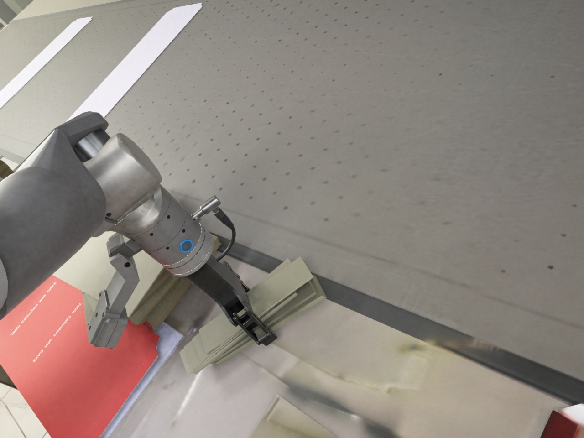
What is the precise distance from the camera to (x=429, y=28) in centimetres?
80.9

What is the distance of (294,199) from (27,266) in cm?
46.8

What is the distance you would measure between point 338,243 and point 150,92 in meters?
0.802

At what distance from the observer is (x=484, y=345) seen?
0.460m

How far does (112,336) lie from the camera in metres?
0.492

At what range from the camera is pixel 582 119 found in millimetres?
559

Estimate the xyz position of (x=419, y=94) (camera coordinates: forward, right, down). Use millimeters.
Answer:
(720, 195, -190)

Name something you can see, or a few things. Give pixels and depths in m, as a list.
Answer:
- white sheet [153, 45]: 1.393 m

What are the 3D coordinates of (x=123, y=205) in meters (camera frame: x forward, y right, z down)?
(0.409, -0.146, -0.012)

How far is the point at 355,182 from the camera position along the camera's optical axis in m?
0.671

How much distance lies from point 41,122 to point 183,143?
751 mm

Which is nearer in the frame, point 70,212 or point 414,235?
point 70,212

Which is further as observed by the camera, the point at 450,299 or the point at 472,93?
the point at 472,93

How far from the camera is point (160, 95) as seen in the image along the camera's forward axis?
1163 mm

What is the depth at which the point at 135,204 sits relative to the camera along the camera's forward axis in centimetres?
42.5

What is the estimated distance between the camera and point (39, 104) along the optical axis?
1573mm

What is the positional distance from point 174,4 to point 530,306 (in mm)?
1471

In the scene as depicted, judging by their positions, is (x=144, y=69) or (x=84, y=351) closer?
(x=84, y=351)
